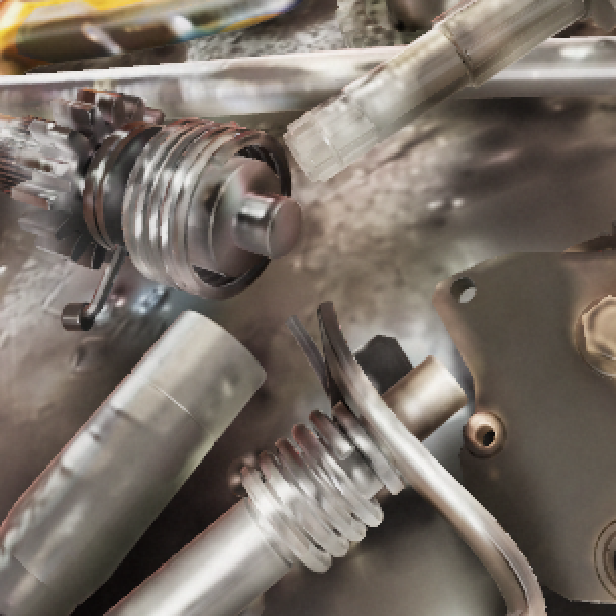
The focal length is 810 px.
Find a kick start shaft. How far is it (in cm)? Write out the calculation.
Position in the image: (77, 178)
Edge pixels: (86, 87), (93, 323)
Size in pixels = √((93 − 86)² + (323 − 87)²) = 236 px
Real size ≈ 6.2 cm
Distance = focal length × real size ÷ size in pixels = 810 × 6.2 ÷ 236 = 21.3 cm
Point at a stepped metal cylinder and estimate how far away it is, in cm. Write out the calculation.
Position in the image: (118, 453)
Edge pixels: (22, 497), (114, 569)
Size in pixels = √((114 − 22)² + (569 − 497)²) = 117 px
Real size ≈ 2.3 cm
Distance = focal length × real size ÷ size in pixels = 810 × 2.3 ÷ 117 = 15.9 cm
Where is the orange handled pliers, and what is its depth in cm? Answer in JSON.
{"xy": [122, 1], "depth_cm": 28.1}
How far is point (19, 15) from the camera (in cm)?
29.3
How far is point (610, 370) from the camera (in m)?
0.139
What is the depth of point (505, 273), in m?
0.156
